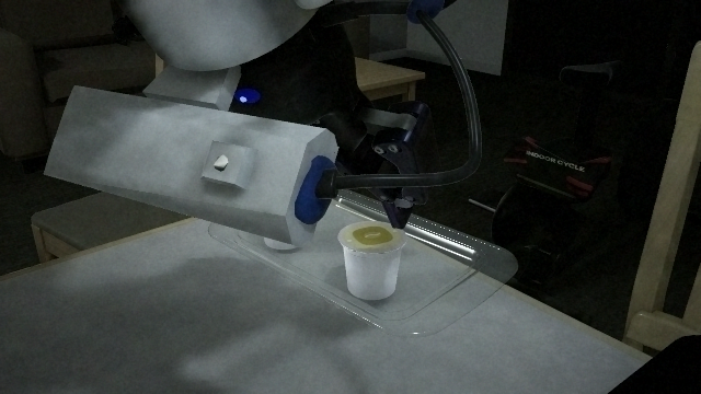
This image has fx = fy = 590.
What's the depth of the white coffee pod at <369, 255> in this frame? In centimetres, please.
41.2 cm.
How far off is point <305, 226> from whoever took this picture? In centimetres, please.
20.8 cm.
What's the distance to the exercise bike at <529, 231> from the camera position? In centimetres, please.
173.9 cm.
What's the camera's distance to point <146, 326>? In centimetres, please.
41.0 cm.
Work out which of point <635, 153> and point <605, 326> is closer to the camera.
Point <605, 326>.
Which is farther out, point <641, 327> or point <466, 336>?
Point <641, 327>.
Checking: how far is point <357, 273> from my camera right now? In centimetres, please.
42.4 cm.
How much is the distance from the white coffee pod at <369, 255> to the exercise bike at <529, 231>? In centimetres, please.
142.5 cm.
